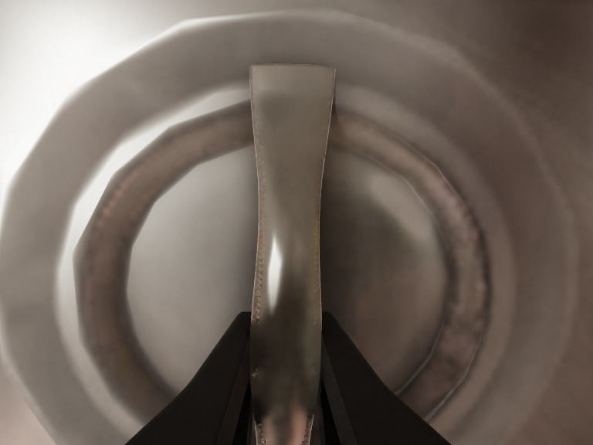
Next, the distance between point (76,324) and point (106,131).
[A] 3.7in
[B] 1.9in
B
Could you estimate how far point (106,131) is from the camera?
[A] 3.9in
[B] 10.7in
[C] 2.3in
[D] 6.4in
A
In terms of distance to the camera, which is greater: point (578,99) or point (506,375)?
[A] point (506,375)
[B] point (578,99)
A
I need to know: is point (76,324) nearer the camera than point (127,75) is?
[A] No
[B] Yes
A
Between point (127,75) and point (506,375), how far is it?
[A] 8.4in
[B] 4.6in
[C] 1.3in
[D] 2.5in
B
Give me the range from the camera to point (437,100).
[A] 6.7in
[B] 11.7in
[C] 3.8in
C
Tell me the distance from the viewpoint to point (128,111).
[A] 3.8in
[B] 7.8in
A
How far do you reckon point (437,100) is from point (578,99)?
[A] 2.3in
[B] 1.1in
B
